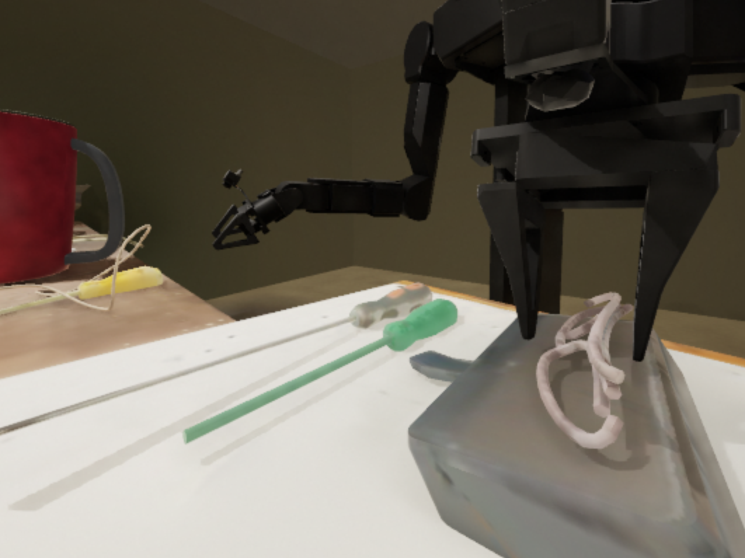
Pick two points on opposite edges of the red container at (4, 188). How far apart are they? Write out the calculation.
Real span ~ 20.2 cm
Edges: (2, 112), (2, 282)
Apparent span = 282 - 112 = 170 px
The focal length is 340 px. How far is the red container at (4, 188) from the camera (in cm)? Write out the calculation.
Depth = focal length * real span / apparent span = 340 * 20.2 / 170 = 40.4 cm
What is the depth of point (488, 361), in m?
0.173
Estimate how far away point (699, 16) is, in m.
0.209
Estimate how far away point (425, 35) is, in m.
0.784
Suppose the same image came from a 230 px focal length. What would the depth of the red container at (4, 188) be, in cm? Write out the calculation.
Depth = focal length * real span / apparent span = 230 * 20.2 / 170 = 27.3 cm
